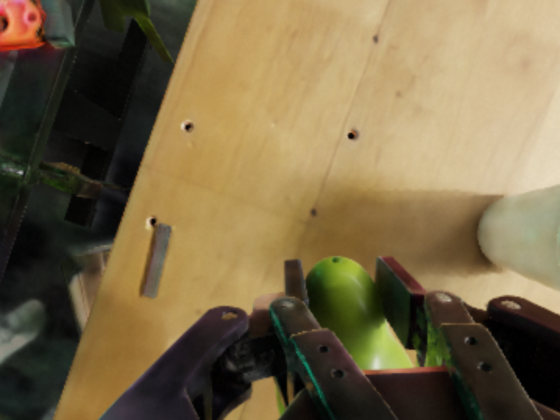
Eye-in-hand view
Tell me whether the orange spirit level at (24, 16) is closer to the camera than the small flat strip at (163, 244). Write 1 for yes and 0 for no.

0

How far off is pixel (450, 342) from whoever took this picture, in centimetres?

9.3 cm

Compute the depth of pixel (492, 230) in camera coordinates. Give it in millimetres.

294 mm

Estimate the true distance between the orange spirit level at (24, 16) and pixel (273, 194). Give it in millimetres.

293 mm

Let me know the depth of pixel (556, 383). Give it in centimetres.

11.0 cm

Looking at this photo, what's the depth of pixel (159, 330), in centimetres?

30.6 cm

